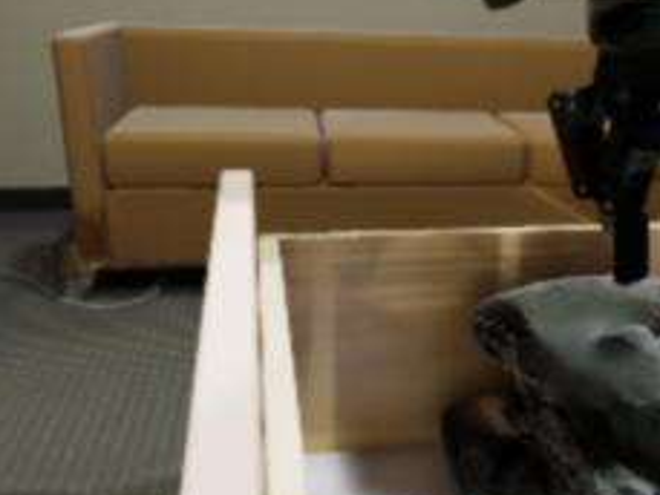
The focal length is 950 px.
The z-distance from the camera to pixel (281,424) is 0.344 m.
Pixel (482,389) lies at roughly 0.632 m from the camera.
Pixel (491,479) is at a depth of 0.519 m.
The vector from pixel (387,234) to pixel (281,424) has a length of 0.273 m.
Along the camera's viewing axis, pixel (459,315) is 0.617 m out.
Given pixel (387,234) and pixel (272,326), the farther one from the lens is pixel (387,234).
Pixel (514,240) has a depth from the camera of 0.606 m.
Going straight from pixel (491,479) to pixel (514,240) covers 0.164 m.
